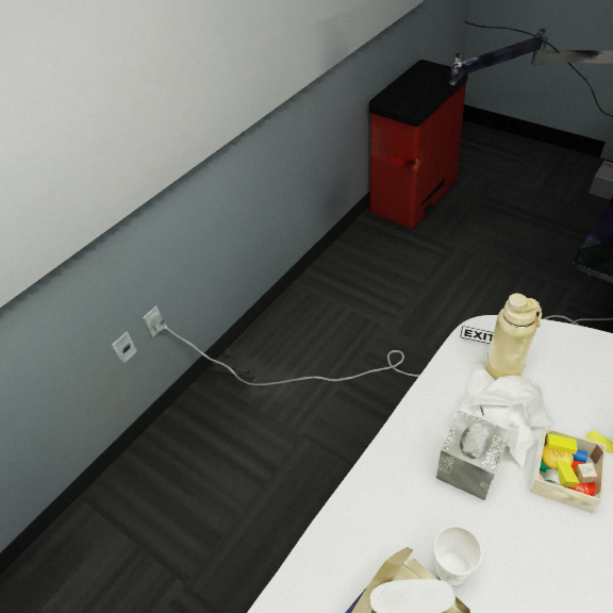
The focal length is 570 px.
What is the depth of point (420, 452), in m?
1.293
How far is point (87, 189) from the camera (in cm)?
147.3
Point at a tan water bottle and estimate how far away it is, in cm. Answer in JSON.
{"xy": [508, 341], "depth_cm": 128.5}
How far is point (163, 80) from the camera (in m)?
1.531
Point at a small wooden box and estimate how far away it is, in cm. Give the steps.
Pixel: (577, 501)
Edge pixels: (560, 502), (580, 437)
Apparent size = √((580 − 560)² + (502 − 437)²) = 68 px
Real size ≈ 14.5 cm
Distance from the camera = focal length × real size / apparent size = 570 × 14.5 / 68 = 121.5 cm
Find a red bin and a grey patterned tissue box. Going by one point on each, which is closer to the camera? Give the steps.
Red bin: pixel (403, 119), depth ≈ 244.2 cm
Grey patterned tissue box: pixel (465, 462), depth ≈ 113.7 cm
Comparison: 113.7 < 244.2
Closer to the camera: grey patterned tissue box
